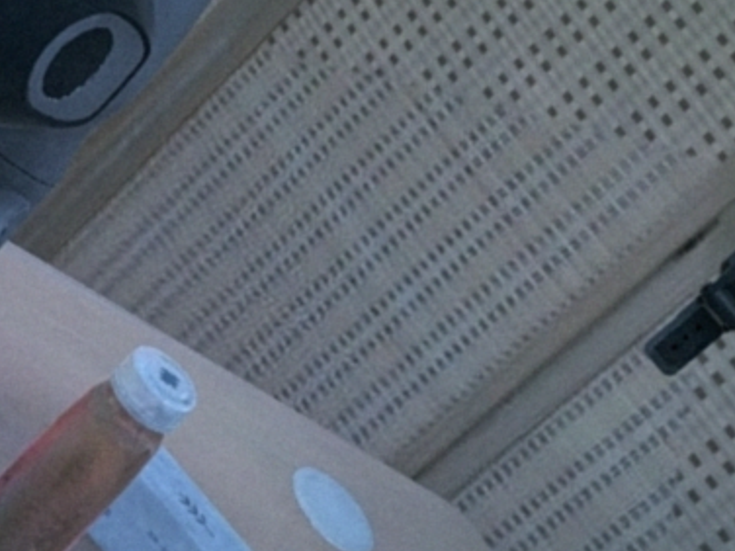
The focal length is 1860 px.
**Question:** How far does point (538,313) sit from the brown bottle at (100,454)? (in m) Format: JSON
**Answer:** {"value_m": 0.77}

**Question:** How far does point (700,548) sit from point (352,389)? (in m) Format: JSON
**Answer:** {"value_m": 0.36}

**Question:** How far does point (675,102) sit from point (608,202)? (in m) Format: JSON
**Answer:** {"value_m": 0.10}

**Question:** How far does point (51,299) sit from point (591,290)? (in m) Format: JSON
**Answer:** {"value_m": 0.53}

**Question:** Figure out the depth difference between point (700,548) and the closer brown bottle at (100,454)
(in m) Format: JSON
**Answer:** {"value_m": 0.63}

